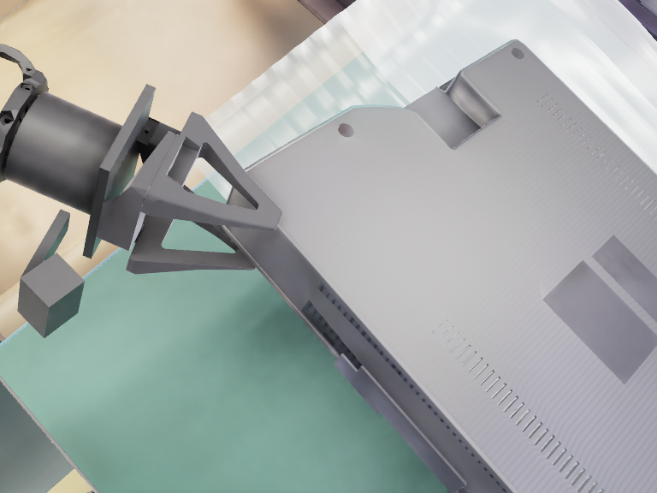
[INFO] straight-line distance the spot at (266, 175) to the spot at (464, 200) (inches): 5.3
[INFO] farther target (the spot at (81, 6), the spot at (464, 200)): spot at (81, 6)
[INFO] farther-by the spot at (56, 17) vs the spot at (609, 187) (inches): 24.9
[INFO] Distance (the spot at (81, 6), the spot at (56, 17)) (inches): 1.5
[INFO] depth of the spot at (356, 280) (inches): 21.7
[INFO] the spot at (266, 175) camera distance (inches): 22.3
